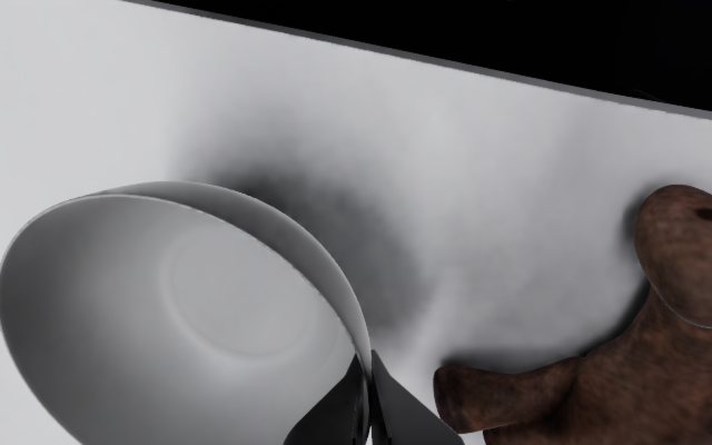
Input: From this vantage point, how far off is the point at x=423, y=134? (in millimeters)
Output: 204 mm
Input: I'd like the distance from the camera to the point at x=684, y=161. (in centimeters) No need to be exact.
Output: 18 cm
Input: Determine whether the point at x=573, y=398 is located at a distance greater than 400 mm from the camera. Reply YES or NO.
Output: NO
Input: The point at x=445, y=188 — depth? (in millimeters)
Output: 212 mm
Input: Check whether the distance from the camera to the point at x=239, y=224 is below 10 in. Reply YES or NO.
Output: YES
